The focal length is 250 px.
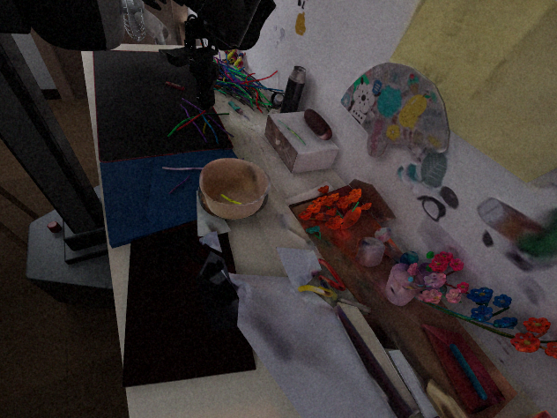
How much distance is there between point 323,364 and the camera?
1.530 feet

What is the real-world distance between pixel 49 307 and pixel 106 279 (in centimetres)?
43.2

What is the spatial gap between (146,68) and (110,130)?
18.73 inches

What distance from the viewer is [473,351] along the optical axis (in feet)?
1.828

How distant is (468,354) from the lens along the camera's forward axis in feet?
1.771

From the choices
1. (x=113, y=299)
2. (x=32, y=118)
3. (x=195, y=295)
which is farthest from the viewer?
(x=113, y=299)

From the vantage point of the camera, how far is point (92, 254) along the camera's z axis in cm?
95.8

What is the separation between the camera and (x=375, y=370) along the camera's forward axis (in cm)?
48.1

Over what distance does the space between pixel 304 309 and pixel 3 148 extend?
2.202 meters

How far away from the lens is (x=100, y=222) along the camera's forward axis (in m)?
0.928

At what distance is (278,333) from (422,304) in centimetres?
37.4

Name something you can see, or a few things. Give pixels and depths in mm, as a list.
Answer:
- black desk mat (132, 133): 805 mm
- pale grey sheet (326, 378): 454 mm
- maroon glasses case (317, 126): 833 mm
- black board (159, 309): 486 mm
- white box (300, 159): 799 mm
- blue mat (125, 195): 644 mm

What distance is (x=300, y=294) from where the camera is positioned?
21.85 inches

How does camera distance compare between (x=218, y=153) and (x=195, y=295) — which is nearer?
(x=195, y=295)

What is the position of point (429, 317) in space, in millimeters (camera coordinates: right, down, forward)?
(359, 258, 589)

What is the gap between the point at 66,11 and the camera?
45.5 cm

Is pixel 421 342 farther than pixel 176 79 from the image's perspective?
No

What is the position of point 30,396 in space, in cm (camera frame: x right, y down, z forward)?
(-91.4, 69.0, 90.8)
